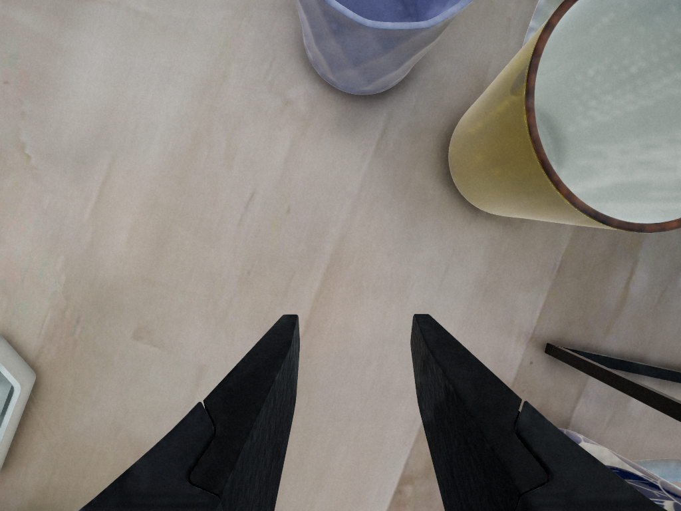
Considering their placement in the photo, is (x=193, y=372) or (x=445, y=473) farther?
(x=193, y=372)

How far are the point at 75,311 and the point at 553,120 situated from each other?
31.1 centimetres

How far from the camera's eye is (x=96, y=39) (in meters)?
0.241

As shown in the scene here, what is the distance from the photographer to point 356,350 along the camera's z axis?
0.263 meters

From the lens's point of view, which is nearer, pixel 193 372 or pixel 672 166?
pixel 672 166

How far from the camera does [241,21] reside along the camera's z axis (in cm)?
24.6

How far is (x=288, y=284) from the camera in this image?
25.7 cm

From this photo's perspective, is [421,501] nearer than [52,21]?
No

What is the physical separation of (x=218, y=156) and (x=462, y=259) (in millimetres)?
165

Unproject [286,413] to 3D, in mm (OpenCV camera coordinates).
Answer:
(-11, 32, 85)

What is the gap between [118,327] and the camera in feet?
0.822

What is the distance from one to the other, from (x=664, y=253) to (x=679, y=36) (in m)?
0.160

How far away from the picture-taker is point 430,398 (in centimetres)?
8.4

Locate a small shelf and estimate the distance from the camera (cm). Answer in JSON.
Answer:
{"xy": [586, 360], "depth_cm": 23.5}

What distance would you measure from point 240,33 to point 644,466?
1.153ft

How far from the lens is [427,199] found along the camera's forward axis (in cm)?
26.1

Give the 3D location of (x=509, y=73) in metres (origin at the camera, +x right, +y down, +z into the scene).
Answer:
(0.067, -0.073, 0.165)

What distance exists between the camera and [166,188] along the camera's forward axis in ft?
0.815
